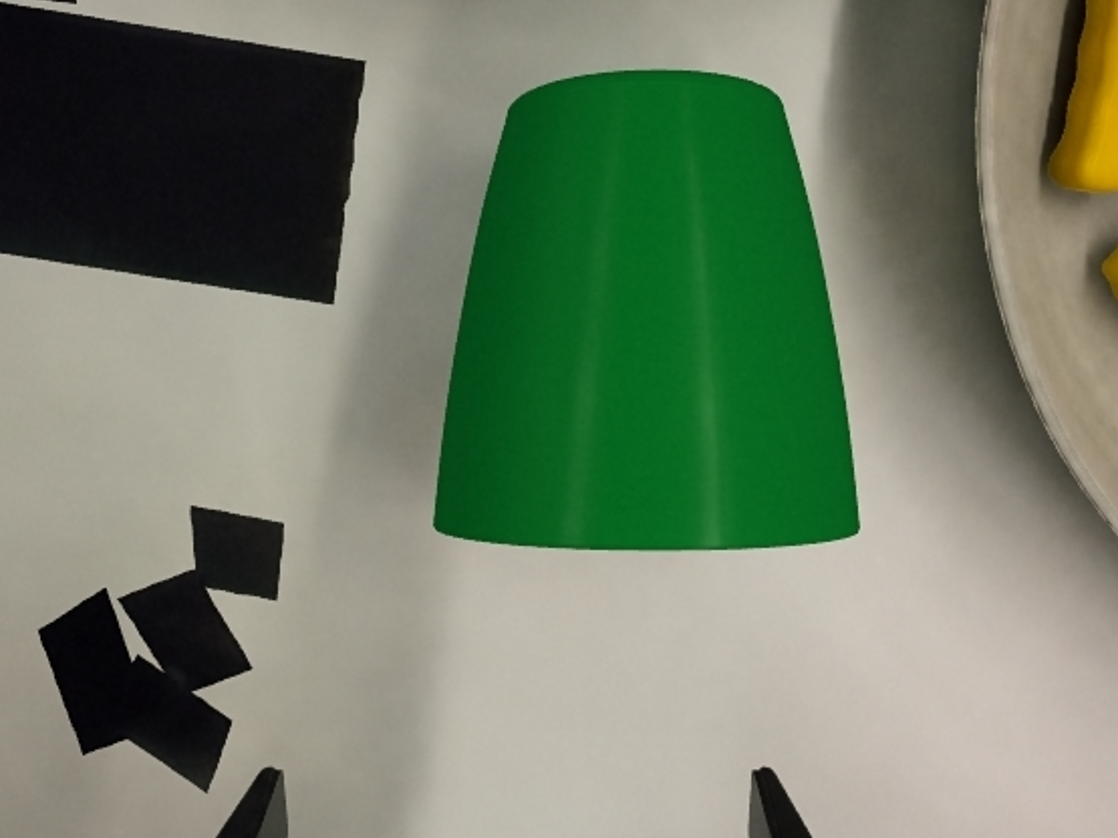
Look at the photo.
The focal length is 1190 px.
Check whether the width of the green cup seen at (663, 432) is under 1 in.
no
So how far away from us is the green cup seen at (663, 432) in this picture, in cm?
It's 18.3 cm away.
